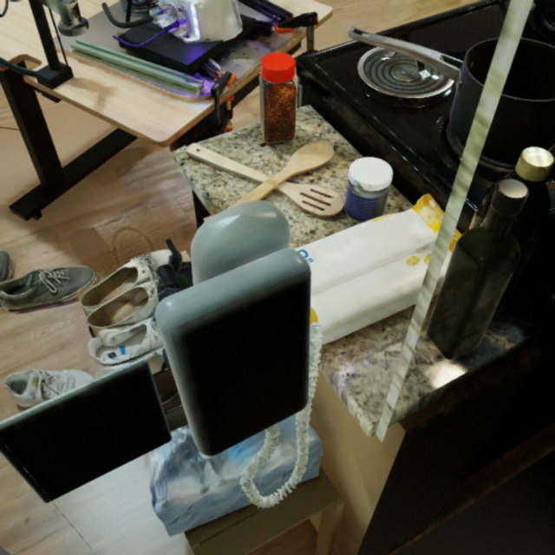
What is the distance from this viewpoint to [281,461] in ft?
3.14

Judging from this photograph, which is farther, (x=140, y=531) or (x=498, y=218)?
(x=140, y=531)

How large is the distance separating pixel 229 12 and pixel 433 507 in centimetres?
117.2

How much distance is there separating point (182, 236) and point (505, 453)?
4.015 ft

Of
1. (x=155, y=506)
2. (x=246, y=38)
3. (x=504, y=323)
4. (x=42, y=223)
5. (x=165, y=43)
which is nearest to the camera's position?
(x=504, y=323)

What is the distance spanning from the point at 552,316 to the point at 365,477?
38.6 centimetres

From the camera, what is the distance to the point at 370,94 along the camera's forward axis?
105.5 cm

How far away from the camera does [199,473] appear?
0.94 m

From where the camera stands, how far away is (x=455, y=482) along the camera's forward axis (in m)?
1.20

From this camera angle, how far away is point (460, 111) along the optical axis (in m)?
0.93

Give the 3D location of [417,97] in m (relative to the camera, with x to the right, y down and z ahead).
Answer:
(0.241, -0.310, 1.025)

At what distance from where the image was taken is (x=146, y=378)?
366mm

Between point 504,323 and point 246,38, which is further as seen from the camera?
point 246,38

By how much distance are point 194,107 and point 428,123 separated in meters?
0.53

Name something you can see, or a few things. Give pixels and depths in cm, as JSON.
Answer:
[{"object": "black rectangular panel", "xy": [237, 336], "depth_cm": 38.2}, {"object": "dark oil bottle", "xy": [453, 311], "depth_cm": 71.9}, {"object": "grey shoe", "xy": [51, 290], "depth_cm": 184.1}, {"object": "pale shoe", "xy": [101, 322], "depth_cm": 125.8}, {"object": "wooden slotted spatula", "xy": [294, 190], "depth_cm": 97.2}, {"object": "blue seasoning jar", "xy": [374, 208], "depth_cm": 91.0}]

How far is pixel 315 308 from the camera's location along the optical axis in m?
0.77

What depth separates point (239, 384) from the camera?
1.395ft

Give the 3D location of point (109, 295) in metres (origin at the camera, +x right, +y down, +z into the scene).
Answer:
(-0.374, 0.040, 1.325)
